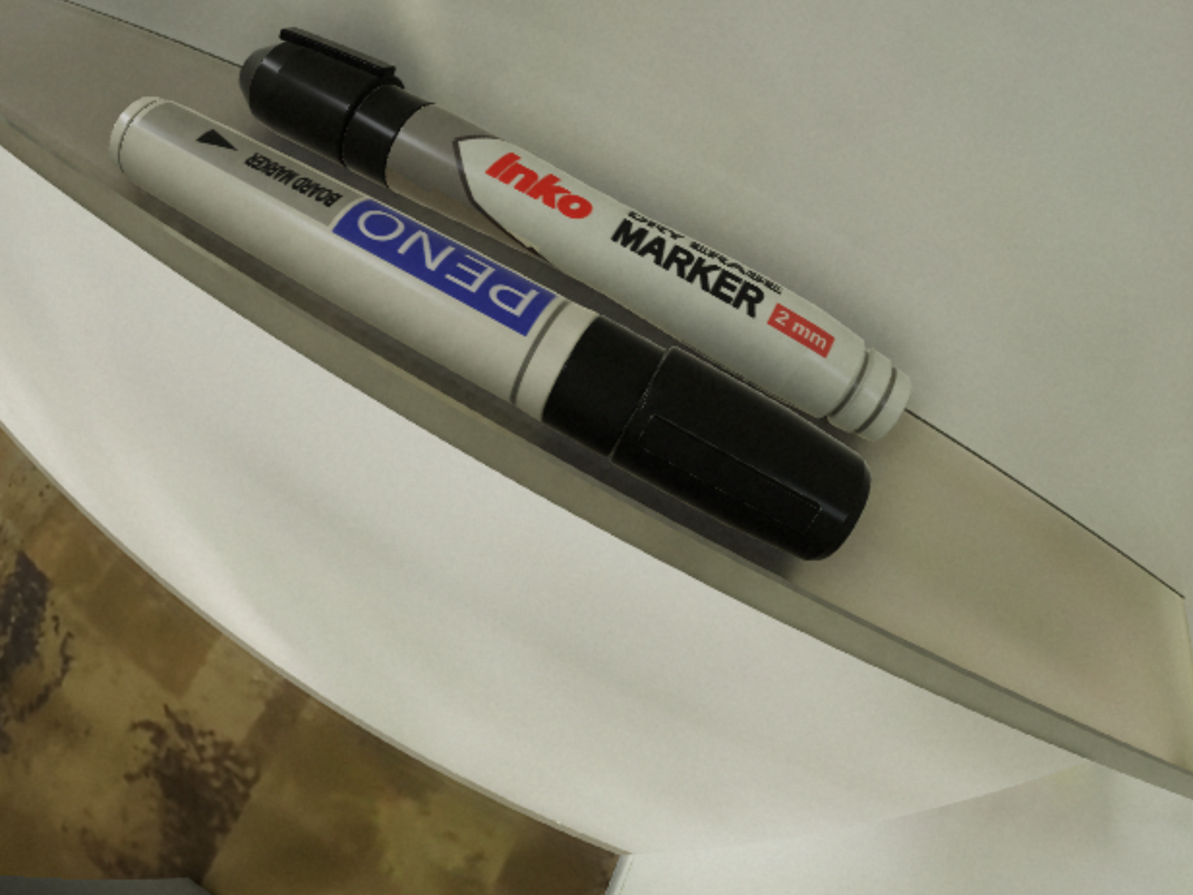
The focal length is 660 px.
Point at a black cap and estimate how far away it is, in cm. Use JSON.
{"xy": [710, 470], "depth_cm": 7.7}
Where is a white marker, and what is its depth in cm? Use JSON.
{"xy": [813, 358], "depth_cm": 9.9}
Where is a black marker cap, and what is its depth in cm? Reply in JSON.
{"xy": [318, 72], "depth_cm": 9.1}
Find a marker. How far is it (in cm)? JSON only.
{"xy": [598, 387], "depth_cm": 7.8}
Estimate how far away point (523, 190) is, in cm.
9.6
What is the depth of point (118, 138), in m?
0.07
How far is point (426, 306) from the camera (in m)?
0.08
